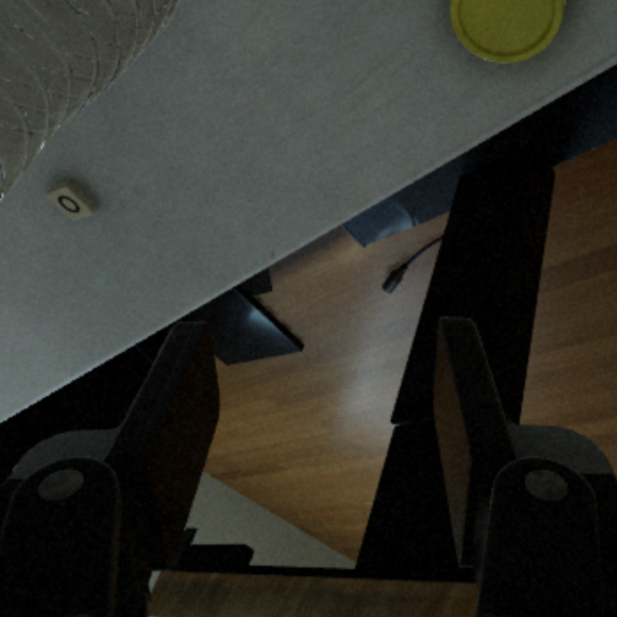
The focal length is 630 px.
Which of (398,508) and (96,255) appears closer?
(96,255)

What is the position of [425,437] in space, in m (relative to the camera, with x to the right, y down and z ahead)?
(0.110, 0.120, 0.583)

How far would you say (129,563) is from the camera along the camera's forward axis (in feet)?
0.269

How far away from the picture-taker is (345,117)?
23.0cm

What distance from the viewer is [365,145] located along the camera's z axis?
23.7 centimetres

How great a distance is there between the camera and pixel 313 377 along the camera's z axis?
5.764 ft

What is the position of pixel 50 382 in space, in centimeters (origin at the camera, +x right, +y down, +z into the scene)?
(-21.6, 6.2, 55.2)

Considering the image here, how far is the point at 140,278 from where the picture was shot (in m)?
0.369

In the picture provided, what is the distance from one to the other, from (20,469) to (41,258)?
32.9 centimetres

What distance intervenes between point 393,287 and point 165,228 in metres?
0.998

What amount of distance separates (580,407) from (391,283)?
22.65 inches

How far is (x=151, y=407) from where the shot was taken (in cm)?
9.3

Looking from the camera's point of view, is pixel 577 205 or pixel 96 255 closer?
pixel 96 255

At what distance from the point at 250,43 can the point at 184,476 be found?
16.8cm

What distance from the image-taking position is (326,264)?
134.4cm

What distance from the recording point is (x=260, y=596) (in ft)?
1.747

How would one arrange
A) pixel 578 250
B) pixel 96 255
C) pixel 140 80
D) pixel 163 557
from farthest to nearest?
pixel 578 250
pixel 96 255
pixel 140 80
pixel 163 557
